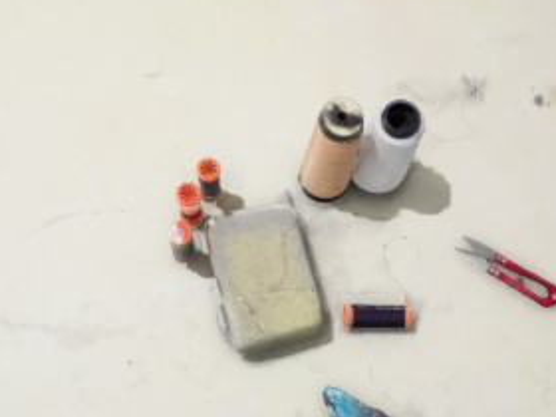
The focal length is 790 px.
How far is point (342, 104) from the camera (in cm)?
59.3
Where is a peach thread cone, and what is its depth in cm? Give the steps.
Location: (324, 153)
Edges: (309, 142), (355, 157)
Apparent size = sqrt((355 - 309)^2 + (157 - 142)^2) = 48 px
True size ≈ 3.8 cm
Depth = focal length * true size / apparent size = 790 * 3.8 / 48 = 62.5 cm
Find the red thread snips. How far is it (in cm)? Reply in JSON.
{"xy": [513, 267], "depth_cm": 70.7}
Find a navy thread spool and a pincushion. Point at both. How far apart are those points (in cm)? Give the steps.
Navy thread spool: pixel (376, 318), depth ≈ 66.6 cm
Pincushion: pixel (277, 247), depth ≈ 65.1 cm
Offset in the image plane ≈ 10.2 cm
Depth offset = 66.6 - 65.1 = 1.5 cm
Distance = sqrt(offset in the image plane^2 + depth offset^2) = sqrt(10.2^2 + 1.5^2) = 10.3 cm
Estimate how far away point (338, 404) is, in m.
0.65
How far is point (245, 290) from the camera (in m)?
0.64
